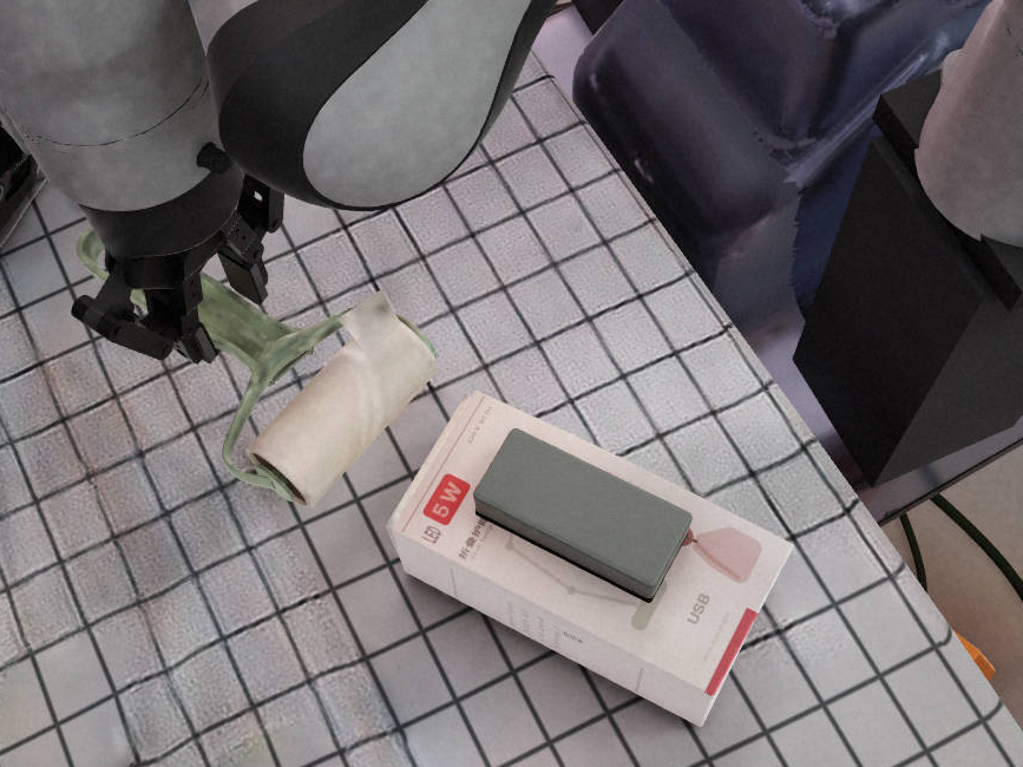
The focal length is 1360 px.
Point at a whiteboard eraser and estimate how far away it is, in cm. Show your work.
Location: (546, 491)
Opposite edges: (488, 467), (673, 560)
Size in the image = sqrt((673 - 488)^2 + (560 - 467)^2) = 207 px
True size: about 11.2 cm
Distance from the camera = focal length * true size / size in the image = 1360 * 11.2 / 207 = 73.6 cm
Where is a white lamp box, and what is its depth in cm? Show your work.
Location: (668, 644)
Opposite edges: (420, 468), (746, 635)
Size in the image = sqrt((746 - 420)^2 + (635 - 468)^2) = 366 px
True size: about 20.3 cm
Distance from the camera = focal length * true size / size in the image = 1360 * 20.3 / 366 = 75.4 cm
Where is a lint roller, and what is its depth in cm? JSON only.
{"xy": [302, 457], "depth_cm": 66.6}
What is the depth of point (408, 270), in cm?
92.6
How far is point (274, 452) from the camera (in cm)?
66.6
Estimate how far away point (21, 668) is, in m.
0.839
